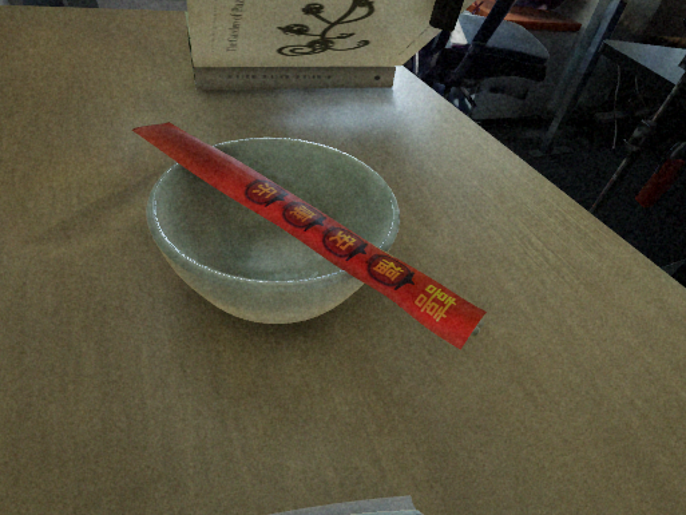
Say the depth of the surface at x=502, y=327.
25.4 cm
Along the viewing direction, how far away is the chair seen at x=455, y=66?
154.2 cm
I want to know how far the surface at x=417, y=220 is from the camera.
32.4 cm
